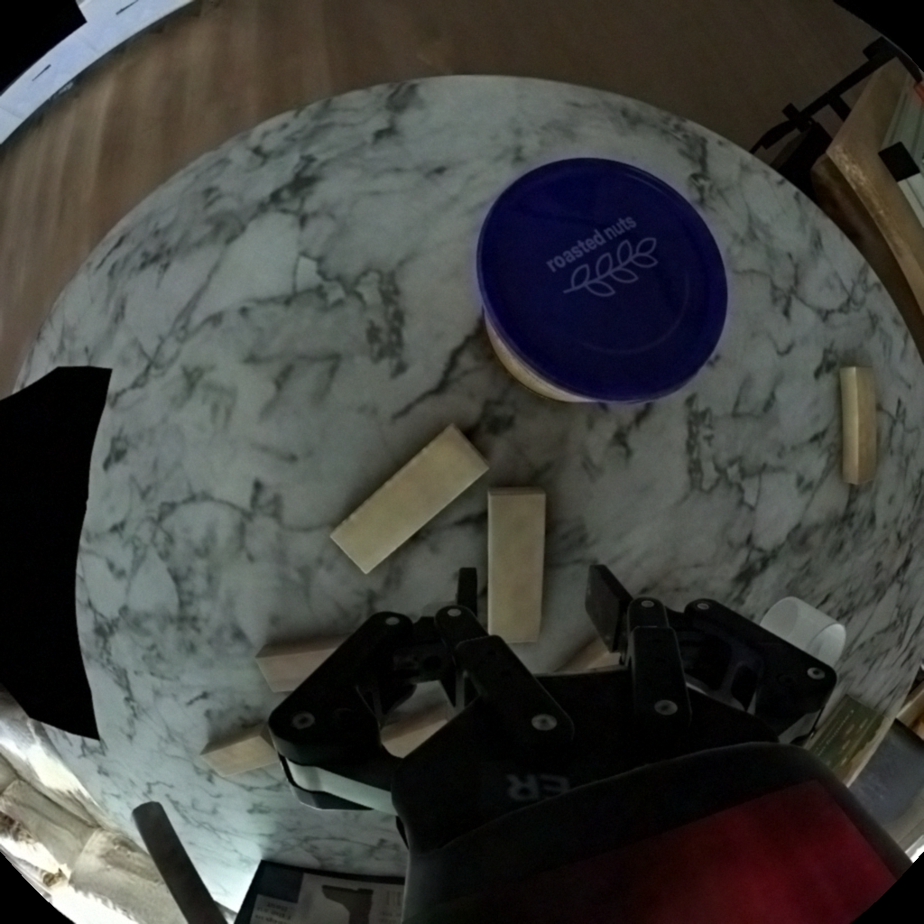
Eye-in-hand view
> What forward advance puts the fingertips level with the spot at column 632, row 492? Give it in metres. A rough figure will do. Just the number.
0.03
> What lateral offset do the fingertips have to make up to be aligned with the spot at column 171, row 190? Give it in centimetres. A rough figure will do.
left by 20
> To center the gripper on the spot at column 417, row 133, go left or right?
left
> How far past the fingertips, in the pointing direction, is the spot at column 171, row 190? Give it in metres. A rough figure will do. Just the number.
0.03
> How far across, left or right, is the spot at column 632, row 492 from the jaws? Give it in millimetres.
right by 55
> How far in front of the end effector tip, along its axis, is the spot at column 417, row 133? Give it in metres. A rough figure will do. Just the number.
0.03
